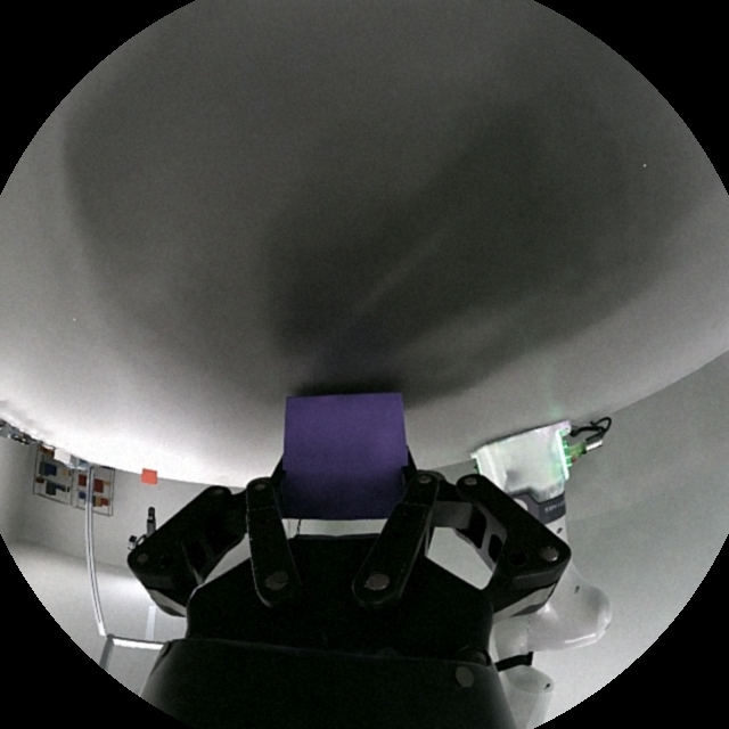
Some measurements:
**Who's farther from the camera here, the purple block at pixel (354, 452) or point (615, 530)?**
point (615, 530)

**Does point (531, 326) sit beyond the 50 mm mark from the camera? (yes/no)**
Yes.

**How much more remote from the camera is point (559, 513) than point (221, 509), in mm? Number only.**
193

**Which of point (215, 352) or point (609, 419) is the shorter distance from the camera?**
point (215, 352)

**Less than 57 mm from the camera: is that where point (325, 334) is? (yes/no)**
No.

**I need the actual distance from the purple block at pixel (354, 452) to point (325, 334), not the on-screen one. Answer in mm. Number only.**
60

